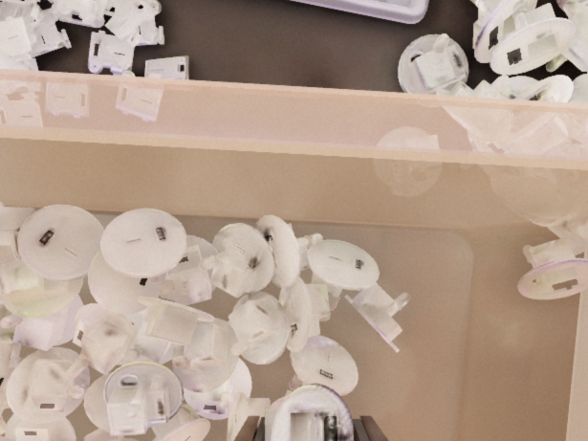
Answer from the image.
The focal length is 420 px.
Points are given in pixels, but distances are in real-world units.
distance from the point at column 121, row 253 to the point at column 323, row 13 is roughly 14.2 centimetres
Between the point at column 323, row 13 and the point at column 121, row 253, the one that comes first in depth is the point at column 121, row 253.
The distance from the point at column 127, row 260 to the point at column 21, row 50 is 10.7 centimetres.
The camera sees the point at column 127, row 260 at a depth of 16.9 centimetres.
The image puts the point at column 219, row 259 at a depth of 18.4 centimetres.
